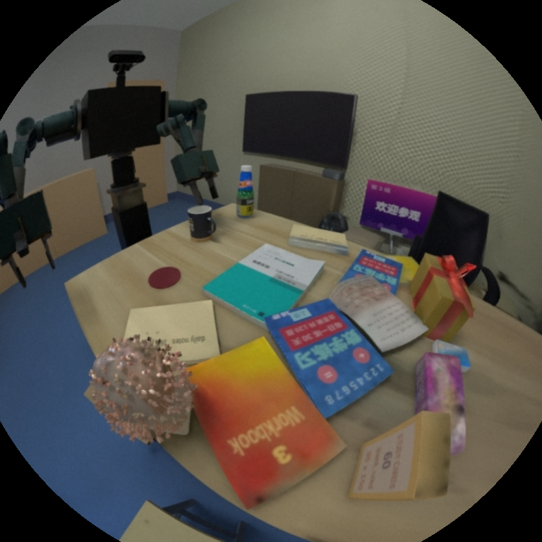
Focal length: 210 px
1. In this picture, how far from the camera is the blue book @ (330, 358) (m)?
0.330
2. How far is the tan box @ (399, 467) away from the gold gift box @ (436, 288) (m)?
0.378
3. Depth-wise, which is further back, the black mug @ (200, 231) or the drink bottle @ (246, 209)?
drink bottle
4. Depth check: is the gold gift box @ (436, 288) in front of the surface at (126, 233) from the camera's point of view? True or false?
true
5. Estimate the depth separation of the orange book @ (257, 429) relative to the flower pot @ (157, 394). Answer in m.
0.083
